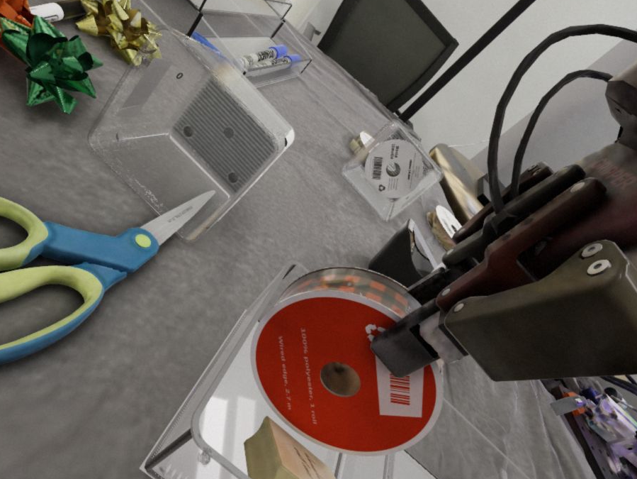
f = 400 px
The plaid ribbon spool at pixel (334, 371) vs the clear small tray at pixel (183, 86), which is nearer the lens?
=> plaid ribbon spool
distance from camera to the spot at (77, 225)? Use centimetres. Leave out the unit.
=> 22.7
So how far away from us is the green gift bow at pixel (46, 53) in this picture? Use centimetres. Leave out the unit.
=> 24.2
